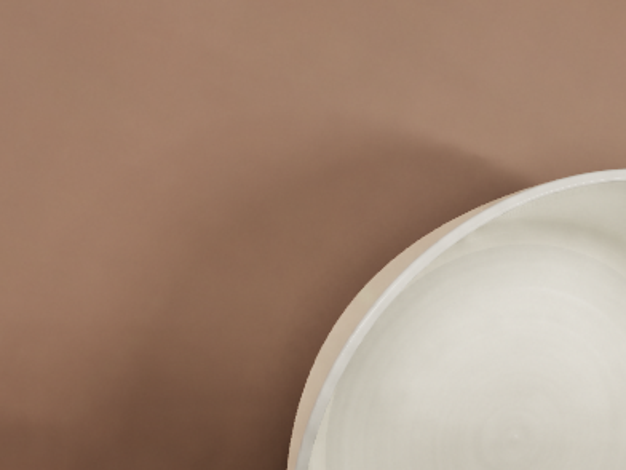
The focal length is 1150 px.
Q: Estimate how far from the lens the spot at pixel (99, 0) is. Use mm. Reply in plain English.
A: Looks like 214 millimetres.
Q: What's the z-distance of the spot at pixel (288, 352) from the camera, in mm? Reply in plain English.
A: Close to 230 millimetres.
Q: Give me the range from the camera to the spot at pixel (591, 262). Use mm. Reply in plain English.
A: 240 millimetres.
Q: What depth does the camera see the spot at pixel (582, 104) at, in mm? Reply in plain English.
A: About 240 millimetres.
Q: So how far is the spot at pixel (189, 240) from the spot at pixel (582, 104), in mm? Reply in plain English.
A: They're about 86 millimetres apart.
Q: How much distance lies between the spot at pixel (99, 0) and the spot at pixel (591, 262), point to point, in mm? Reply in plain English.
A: About 111 millimetres, straight-line.
